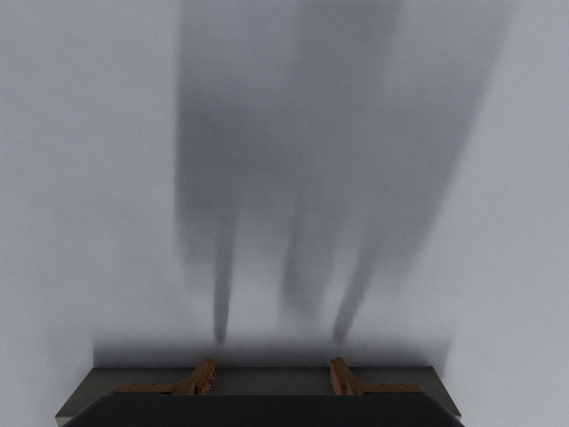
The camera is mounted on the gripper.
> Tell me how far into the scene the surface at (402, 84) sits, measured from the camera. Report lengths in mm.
145
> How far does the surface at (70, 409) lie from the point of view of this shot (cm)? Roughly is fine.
17
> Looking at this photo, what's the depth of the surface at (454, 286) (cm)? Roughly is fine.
18
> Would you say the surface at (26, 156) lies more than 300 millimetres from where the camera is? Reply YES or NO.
NO.
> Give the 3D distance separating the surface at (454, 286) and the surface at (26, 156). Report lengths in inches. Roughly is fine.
10
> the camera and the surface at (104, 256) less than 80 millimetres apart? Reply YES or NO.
NO.
